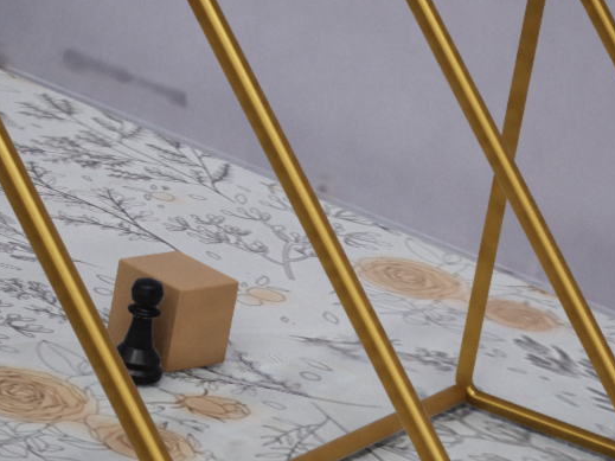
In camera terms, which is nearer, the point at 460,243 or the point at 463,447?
the point at 463,447

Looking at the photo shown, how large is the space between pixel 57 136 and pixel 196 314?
22.7cm

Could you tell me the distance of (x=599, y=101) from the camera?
1.01 metres

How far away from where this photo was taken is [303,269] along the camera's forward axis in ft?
3.15

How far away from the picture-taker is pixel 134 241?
955 mm

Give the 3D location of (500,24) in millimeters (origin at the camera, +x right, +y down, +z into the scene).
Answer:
(69, -74, 1026)

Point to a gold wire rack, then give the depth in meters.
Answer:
(125, 398), 0.501 meters

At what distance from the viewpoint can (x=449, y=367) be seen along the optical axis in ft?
2.93

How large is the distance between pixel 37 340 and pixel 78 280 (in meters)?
0.35

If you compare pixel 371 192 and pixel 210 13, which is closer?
pixel 210 13

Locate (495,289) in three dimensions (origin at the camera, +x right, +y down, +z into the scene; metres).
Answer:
(0.065, 0.020, 0.978)

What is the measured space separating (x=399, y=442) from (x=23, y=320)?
124mm

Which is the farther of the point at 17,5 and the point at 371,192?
the point at 17,5

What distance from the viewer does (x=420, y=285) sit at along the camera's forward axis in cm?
96.7

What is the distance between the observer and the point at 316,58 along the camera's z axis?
107.7 cm

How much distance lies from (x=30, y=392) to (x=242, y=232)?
190 millimetres

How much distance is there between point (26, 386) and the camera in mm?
813

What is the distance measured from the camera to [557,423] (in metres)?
0.85
